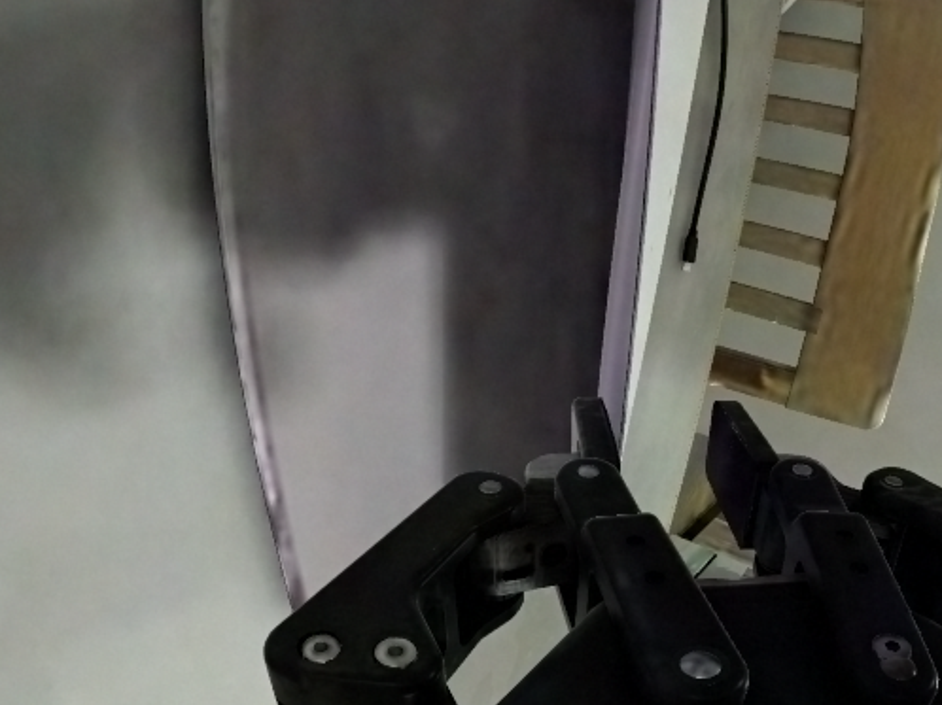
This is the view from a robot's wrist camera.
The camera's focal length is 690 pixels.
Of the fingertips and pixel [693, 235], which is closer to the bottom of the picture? The fingertips
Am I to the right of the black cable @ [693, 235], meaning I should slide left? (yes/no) No
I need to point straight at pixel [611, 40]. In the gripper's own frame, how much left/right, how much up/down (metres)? 0.001 metres to the right, 0.110 metres up
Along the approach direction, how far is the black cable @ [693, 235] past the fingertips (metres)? 0.259 metres
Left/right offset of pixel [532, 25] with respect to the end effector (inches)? 1.2 inches to the left
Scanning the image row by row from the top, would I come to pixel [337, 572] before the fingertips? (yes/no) No
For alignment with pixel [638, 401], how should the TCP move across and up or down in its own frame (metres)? 0.038 metres to the right, 0.097 metres down
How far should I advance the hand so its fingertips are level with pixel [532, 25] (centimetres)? 7.5 centimetres
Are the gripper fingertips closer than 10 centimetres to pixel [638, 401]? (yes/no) No
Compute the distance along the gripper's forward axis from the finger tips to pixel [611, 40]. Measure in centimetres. 11.2 centimetres
